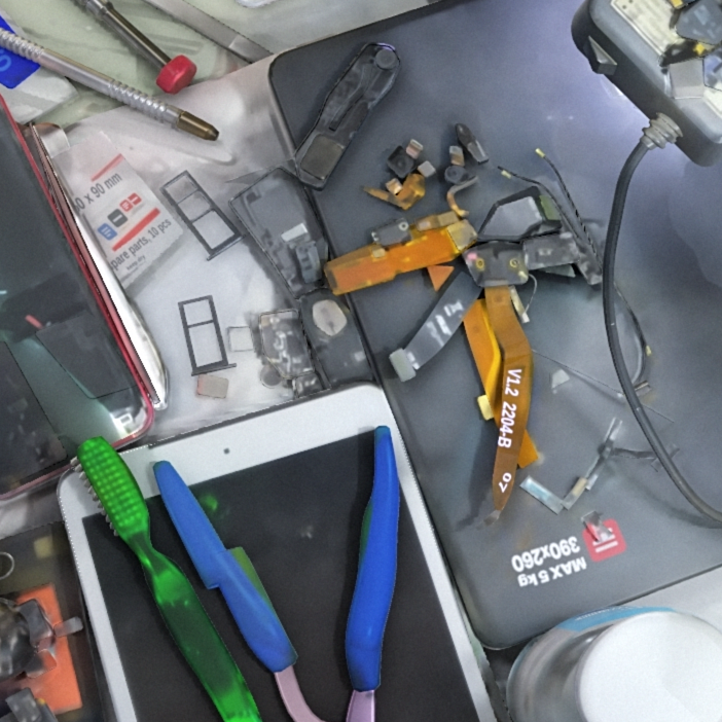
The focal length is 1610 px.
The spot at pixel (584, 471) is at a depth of 64.6 cm.
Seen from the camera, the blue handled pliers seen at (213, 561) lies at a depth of 62.6 cm.
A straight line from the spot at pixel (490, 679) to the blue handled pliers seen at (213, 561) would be 11.7 cm long.
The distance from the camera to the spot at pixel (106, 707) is 63.9 cm.
